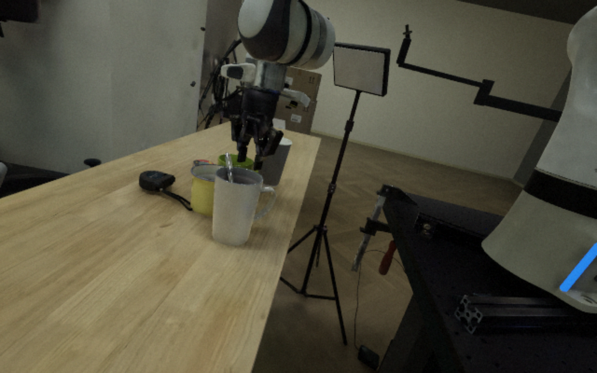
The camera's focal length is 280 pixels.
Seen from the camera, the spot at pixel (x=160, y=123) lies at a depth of 2.07 m.
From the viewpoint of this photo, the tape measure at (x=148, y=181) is 0.62 m away.
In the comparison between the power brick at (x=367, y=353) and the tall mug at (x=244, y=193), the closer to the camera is the tall mug.
